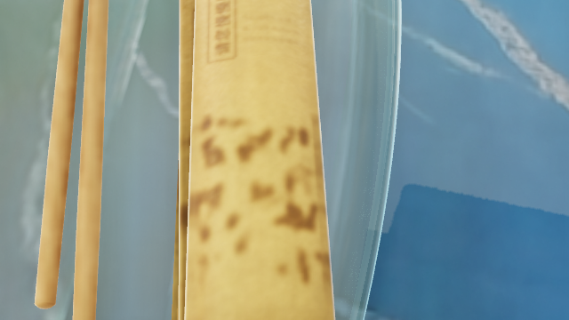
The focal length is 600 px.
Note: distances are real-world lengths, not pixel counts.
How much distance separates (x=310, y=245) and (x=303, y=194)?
1.3cm

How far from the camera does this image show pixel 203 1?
0.167 metres

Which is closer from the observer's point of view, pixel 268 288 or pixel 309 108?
pixel 268 288

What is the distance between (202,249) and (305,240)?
2.3cm

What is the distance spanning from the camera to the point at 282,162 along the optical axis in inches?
5.59

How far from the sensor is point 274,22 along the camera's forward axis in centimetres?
16.0

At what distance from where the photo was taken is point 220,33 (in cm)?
15.9

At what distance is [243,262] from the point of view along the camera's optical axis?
0.130m

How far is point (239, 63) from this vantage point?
0.504 ft

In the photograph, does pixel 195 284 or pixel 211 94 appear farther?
pixel 211 94

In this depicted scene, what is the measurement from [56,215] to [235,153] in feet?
0.156

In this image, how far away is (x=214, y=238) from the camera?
13.4 cm

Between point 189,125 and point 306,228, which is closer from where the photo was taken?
point 306,228

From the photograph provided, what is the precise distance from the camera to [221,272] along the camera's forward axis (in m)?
0.130

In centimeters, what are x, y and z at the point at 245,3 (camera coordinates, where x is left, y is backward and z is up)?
(1.1, -16.2, 4.3)

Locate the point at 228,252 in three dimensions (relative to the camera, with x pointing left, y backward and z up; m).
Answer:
(0.012, -0.132, -0.021)
